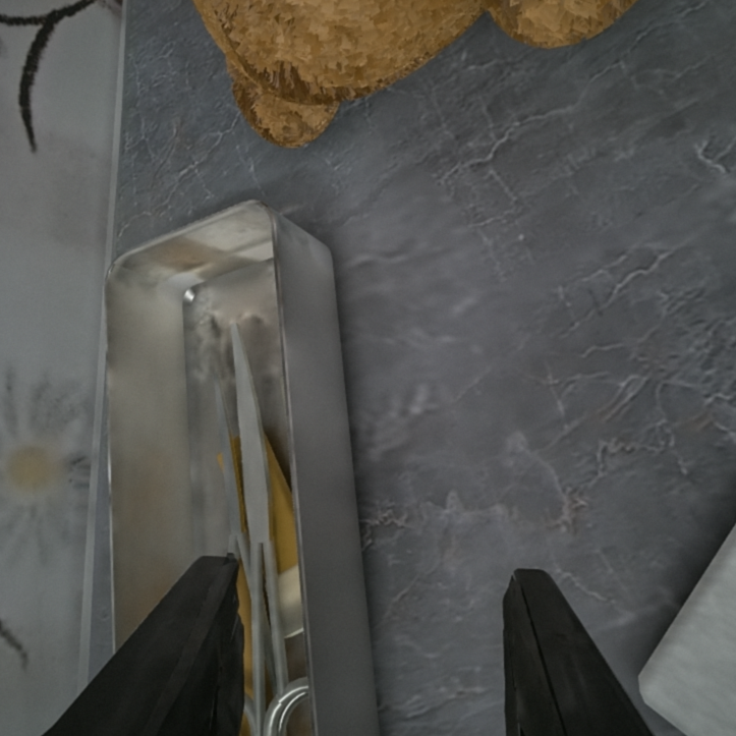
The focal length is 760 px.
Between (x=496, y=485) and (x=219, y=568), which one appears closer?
(x=219, y=568)

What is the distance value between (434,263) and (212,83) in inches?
5.01

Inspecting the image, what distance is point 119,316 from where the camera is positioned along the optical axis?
9.80 inches

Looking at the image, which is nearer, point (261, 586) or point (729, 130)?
point (729, 130)

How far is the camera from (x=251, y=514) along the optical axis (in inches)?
8.98

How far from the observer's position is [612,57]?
20.5 cm

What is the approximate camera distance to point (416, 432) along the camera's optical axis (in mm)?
220

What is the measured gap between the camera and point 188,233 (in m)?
0.23

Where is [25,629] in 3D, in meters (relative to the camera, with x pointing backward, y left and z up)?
(-0.308, 0.139, -0.106)

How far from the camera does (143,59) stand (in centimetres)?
31.3

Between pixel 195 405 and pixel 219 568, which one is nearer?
pixel 219 568

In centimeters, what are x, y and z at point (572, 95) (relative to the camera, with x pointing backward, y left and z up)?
(-20.9, -5.7, 7.6)

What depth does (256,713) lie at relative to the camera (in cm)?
21.3

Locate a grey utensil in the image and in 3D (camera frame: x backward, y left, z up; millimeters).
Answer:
(234, 511), at (-233, 41, -44)

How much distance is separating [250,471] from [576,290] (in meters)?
0.11

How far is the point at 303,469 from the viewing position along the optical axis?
0.20m

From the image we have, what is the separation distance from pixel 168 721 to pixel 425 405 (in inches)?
6.10

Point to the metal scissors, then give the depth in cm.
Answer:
(257, 496), 22.9 cm
